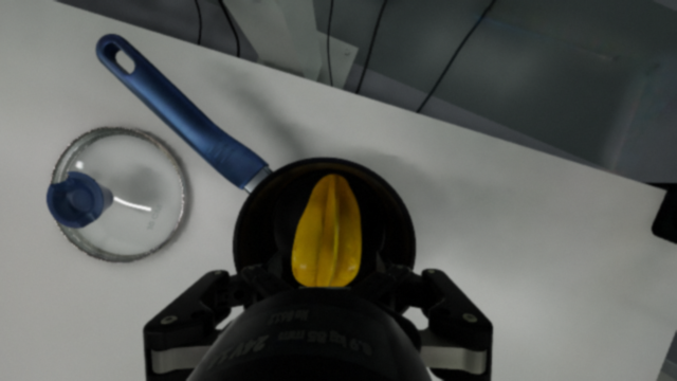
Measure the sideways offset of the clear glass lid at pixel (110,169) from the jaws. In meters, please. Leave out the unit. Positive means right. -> -0.264
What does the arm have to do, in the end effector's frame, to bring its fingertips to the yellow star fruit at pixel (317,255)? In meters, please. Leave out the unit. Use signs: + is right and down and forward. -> -0.014, 0.011, 0.038
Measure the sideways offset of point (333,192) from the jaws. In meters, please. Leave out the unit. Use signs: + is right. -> 0.003
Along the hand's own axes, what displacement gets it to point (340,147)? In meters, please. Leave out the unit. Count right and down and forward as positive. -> 0.010, -0.110, 0.096
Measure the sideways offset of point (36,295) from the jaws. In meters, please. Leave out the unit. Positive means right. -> -0.399
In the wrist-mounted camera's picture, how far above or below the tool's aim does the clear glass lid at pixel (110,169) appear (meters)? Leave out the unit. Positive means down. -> -0.081
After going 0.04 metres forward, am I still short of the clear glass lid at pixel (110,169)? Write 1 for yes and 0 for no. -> 1
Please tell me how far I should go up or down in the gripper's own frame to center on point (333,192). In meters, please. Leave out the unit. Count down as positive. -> -0.057
